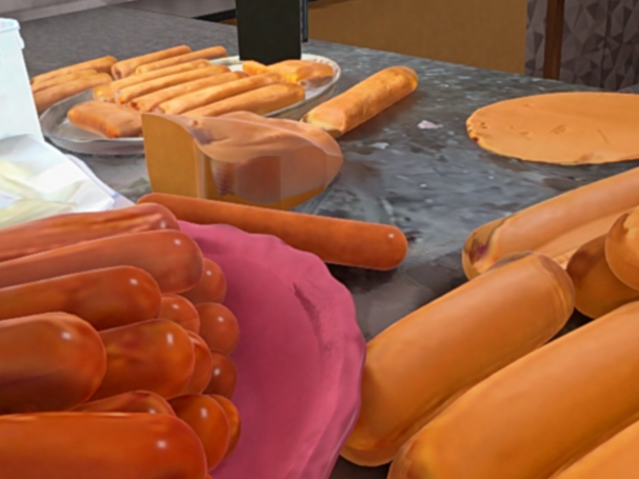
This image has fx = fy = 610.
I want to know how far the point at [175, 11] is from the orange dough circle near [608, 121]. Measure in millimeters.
1267 millimeters

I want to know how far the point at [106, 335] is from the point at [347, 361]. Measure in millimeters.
69 millimeters

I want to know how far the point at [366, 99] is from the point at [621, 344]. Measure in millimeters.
353 millimeters

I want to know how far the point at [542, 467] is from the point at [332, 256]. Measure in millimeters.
142 millimeters

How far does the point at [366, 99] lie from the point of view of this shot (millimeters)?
503 millimeters

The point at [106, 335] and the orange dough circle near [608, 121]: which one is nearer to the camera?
the point at [106, 335]

